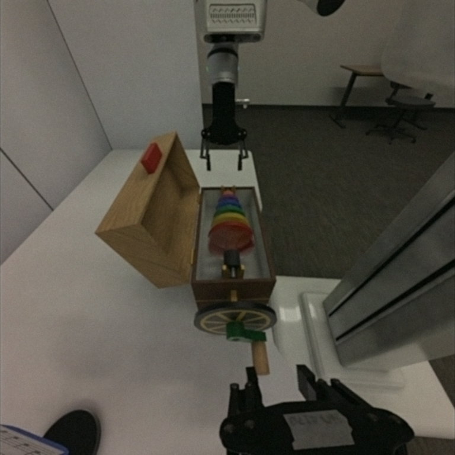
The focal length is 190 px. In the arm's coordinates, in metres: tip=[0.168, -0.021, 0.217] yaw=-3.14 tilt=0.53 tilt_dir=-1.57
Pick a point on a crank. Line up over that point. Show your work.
Crank: at (257, 354)
Where the gripper would land: (254, 393)
Gap right in the picture ~ -0.007 m
Gap up in the picture ~ 0.026 m
Picture right, in the arm's axes = (cos(yaw), sin(yaw)) = (cos(-3.14), sin(-3.14)) = (-1.000, -0.002)
Picture up, in the arm's axes = (-sin(yaw), cos(yaw)) = (0.002, -1.000)
Move = gap right * picture right + gap up * picture up = -0.007 * (-1.000, -0.002) + 0.026 * (0.002, -1.000) = (0.007, -0.026) m
New position = tip + move = (0.168, -0.021) + (0.007, -0.026) = (0.175, -0.047) m
Length of the move = sqrt(0.007**2 + (-0.026)**2) = 0.027 m
Lined up before moving (within 0.02 m)? 0.027 >= 0.02, so no
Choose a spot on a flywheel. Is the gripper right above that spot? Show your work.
Flywheel: at (217, 321)
Where the gripper would land: (254, 393)
Gap right in the picture ~ -0.050 m
Gap up in the picture ~ 0.056 m
Picture right, in the arm's axes = (cos(yaw), sin(yaw)) = (cos(-3.14), sin(-3.14)) = (-1.000, -0.002)
Picture up, in the arm's axes = (-sin(yaw), cos(yaw)) = (0.002, -1.000)
Move = gap right * picture right + gap up * picture up = -0.050 * (-1.000, -0.002) + 0.056 * (0.002, -1.000) = (0.050, -0.056) m
New position = tip + move = (0.168, -0.021) + (0.050, -0.056) = (0.218, -0.077) m
Length of the move = sqrt(0.050**2 + (-0.056)**2) = 0.075 m
Lined up (within 0.02 m)? 0.075 >= 0.02, so no
